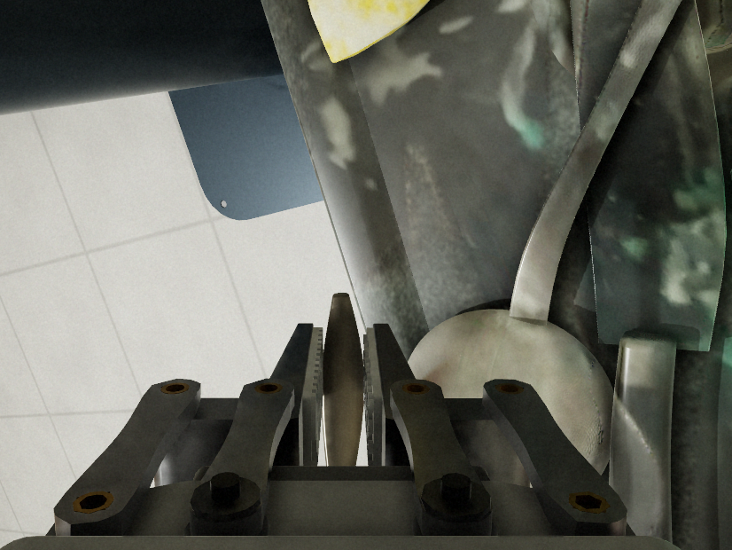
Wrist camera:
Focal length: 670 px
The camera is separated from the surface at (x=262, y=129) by 101 cm.
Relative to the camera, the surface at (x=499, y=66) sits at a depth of 23 cm.
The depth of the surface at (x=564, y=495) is 11 cm.
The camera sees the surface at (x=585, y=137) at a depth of 22 cm.
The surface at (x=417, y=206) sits 27 cm from the camera.
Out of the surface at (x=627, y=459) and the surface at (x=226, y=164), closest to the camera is the surface at (x=627, y=459).
